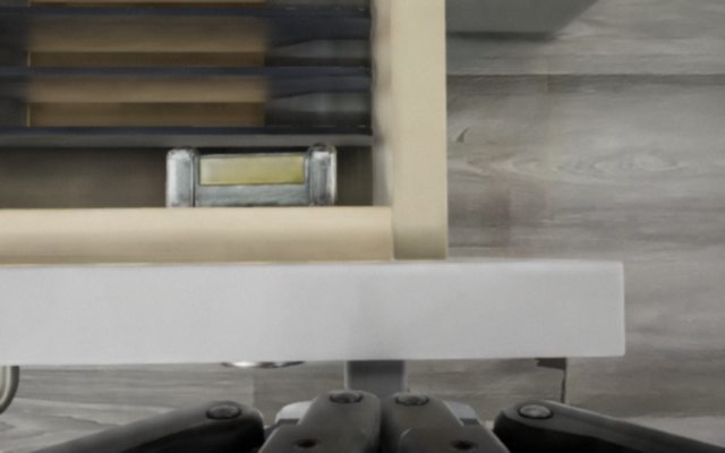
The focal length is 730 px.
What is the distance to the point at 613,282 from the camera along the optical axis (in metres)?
0.143

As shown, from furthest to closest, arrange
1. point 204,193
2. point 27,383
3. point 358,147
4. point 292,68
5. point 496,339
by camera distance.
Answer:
point 27,383 → point 358,147 → point 292,68 → point 204,193 → point 496,339

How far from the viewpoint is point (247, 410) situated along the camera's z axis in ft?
0.362

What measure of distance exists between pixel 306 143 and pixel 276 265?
87 mm

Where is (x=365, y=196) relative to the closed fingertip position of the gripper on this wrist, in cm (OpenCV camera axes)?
(-0.2, -4.7, 6.7)

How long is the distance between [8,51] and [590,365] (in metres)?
0.870

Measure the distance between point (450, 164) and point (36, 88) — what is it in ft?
2.545

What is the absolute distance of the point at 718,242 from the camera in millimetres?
976

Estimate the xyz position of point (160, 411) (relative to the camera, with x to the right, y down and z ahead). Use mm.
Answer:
(-259, 238, 934)

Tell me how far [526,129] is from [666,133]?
0.191 metres

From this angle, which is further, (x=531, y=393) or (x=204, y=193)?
(x=531, y=393)

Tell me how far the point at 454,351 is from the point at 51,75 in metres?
0.139

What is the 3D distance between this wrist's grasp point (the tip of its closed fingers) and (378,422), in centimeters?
5.4

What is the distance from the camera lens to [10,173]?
0.224m

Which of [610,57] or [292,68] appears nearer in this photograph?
[292,68]

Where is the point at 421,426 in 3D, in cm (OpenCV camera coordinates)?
(0.8, 2.8, 10.3)

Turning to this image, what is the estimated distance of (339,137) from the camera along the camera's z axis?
0.212m

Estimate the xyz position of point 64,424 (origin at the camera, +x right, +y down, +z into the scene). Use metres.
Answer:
(-0.380, 0.252, 0.928)

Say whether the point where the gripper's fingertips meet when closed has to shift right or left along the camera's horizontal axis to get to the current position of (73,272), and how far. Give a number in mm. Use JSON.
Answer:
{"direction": "left", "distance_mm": 58}

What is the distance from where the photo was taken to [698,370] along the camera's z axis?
96.7cm

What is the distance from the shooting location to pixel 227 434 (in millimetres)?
102

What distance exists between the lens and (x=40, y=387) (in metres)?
0.929

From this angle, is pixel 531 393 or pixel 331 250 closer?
pixel 331 250

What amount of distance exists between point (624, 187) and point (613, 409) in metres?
0.294

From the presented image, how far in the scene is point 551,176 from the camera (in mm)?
969

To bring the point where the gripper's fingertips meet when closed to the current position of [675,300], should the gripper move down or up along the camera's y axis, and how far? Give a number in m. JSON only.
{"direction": "down", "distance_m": 0.061}

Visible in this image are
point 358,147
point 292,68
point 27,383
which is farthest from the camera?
point 27,383
